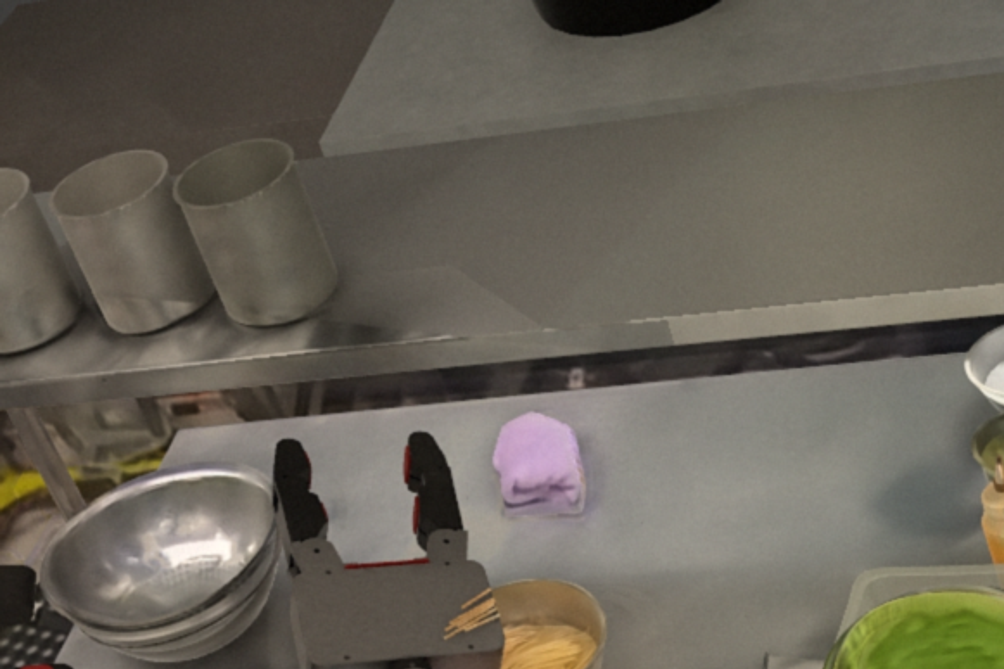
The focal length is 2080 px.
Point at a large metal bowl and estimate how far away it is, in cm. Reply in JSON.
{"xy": [192, 562], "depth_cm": 218.3}
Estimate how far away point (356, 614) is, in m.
1.844
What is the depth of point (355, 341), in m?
1.636
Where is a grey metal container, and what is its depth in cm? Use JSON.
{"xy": [125, 270], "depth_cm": 167.7}
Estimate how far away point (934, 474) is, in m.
2.085
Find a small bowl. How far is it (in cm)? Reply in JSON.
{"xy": [527, 595], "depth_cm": 198.3}
